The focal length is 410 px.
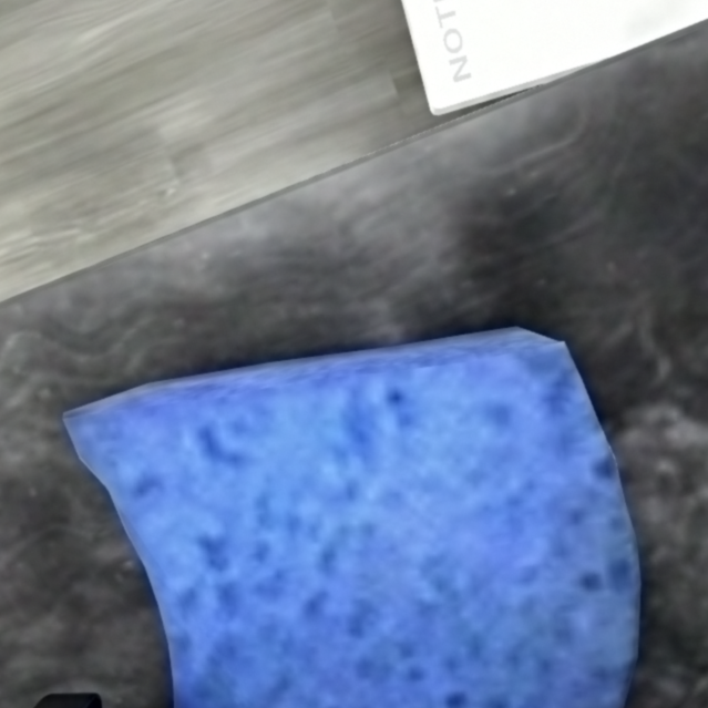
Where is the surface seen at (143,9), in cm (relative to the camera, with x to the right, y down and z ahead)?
(-42.9, -73.2, 87.0)

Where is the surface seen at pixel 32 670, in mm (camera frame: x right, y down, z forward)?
(-66, 65, 100)

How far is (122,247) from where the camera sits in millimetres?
975

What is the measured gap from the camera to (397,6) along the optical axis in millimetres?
804

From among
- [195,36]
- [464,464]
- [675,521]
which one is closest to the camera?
[464,464]

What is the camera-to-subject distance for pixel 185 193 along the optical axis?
3.063ft

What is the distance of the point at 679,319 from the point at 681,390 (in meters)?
0.014

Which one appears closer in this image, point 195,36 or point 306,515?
point 306,515

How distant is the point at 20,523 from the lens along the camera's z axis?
0.307ft

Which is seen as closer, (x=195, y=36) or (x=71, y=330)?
(x=71, y=330)

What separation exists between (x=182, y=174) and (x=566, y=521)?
104.7cm

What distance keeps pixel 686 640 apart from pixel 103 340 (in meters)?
0.131

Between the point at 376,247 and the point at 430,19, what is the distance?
0.516 feet

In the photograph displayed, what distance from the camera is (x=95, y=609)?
9.6 centimetres

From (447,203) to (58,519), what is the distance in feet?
0.323

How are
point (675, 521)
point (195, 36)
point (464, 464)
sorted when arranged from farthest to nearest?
point (195, 36)
point (675, 521)
point (464, 464)

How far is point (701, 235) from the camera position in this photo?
0.219 feet

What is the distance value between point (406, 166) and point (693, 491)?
0.084 m

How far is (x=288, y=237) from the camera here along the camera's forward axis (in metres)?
0.076

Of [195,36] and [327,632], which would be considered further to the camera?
[195,36]

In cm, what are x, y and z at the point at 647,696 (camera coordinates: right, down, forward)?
(6.3, 7.1, 8.5)

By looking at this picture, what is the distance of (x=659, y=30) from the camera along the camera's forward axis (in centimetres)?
15.4

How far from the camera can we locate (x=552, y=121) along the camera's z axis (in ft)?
0.218
